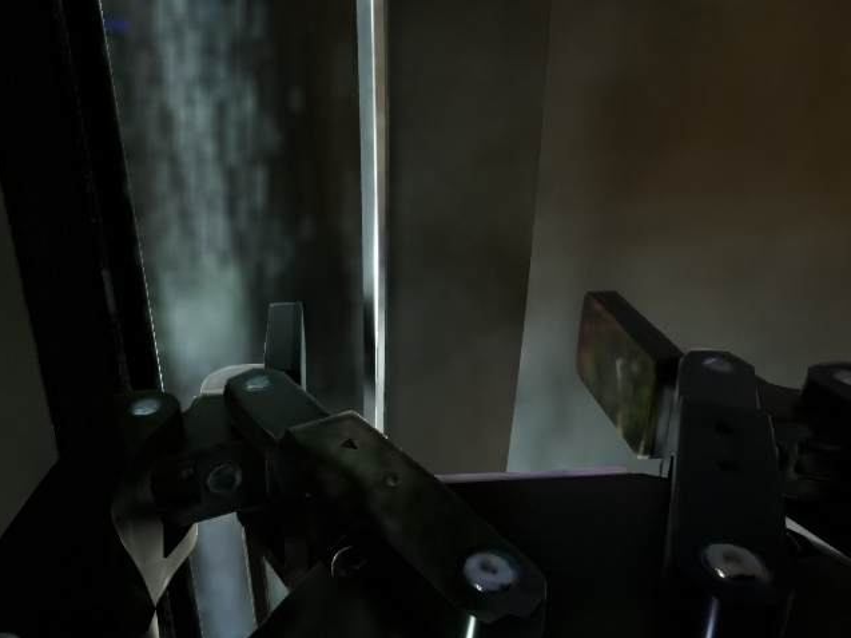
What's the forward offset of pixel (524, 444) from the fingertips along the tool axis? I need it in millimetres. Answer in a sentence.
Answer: Counting only the direction the gripper points, pixel (524, 444) is ahead of the jaw tips by 34 millimetres.
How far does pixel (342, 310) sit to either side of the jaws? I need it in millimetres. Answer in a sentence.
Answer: The left/right gap between the gripper fingers and pixel (342, 310) measures 22 millimetres left.
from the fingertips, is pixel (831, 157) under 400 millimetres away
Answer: Yep
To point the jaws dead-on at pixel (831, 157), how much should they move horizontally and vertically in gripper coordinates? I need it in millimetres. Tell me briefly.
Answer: Shift 168 millimetres right and 20 millimetres up.
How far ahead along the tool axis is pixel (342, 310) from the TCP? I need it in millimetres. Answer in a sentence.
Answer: Depth-wise, along the approach, pixel (342, 310) lies in front of the fingers by 15 millimetres.
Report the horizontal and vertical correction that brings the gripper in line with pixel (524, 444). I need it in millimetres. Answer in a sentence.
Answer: Pointing the fingers straight at pixel (524, 444) calls for a shift of 38 millimetres right and 58 millimetres down.
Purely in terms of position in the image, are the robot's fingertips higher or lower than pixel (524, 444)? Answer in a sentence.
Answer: The robot's fingertips are higher in the image.
